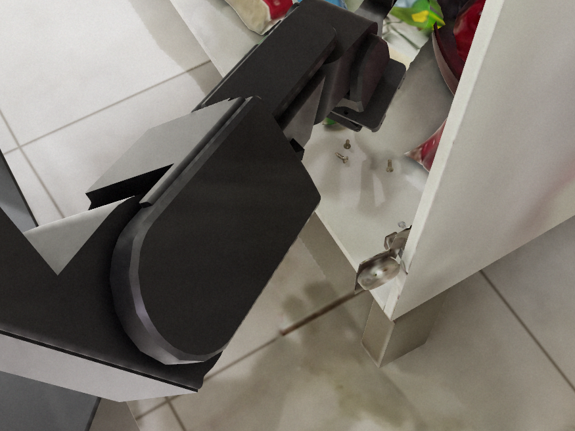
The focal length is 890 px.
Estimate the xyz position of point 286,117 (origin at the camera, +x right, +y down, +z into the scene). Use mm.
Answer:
(-1, -63, 570)

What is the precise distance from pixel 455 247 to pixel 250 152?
1.047ft

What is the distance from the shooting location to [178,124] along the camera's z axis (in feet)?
1.76

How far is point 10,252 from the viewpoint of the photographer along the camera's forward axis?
38.6 cm

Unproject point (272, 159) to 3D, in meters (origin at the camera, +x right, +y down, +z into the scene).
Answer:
(-0.009, -0.033, 0.512)

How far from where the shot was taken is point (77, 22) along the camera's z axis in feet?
4.01

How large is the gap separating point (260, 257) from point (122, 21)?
2.696 ft

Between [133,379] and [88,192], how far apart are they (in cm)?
12.5

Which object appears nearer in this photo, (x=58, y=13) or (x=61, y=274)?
(x=61, y=274)

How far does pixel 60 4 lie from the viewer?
123.7 cm

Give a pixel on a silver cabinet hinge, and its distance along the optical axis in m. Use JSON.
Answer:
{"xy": [382, 265], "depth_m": 0.727}

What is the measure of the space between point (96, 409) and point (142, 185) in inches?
11.34

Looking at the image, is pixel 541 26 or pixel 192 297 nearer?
pixel 192 297

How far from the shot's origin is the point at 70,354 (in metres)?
0.40

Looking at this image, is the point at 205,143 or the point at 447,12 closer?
the point at 205,143

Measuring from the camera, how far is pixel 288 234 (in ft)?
1.67

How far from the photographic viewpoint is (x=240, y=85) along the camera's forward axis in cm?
57.2

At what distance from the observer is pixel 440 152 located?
0.60 meters
